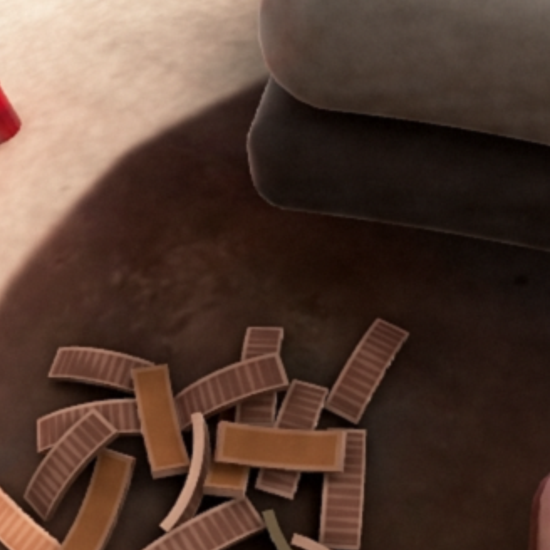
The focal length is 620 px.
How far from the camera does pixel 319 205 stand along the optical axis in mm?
343

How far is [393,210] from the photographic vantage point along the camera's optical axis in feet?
1.088

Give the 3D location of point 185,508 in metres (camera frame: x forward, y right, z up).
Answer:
(0.290, -0.046, -0.116)

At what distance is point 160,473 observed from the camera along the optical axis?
0.308 m

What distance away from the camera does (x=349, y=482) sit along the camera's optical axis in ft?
0.985

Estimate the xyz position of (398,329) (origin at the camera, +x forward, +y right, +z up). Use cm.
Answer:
(36.0, 7.3, -3.2)

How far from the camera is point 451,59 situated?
0.255 m

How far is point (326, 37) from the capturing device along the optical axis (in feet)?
0.861

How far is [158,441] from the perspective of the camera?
1.060ft

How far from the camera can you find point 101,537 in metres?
0.295

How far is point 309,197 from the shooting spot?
338 millimetres
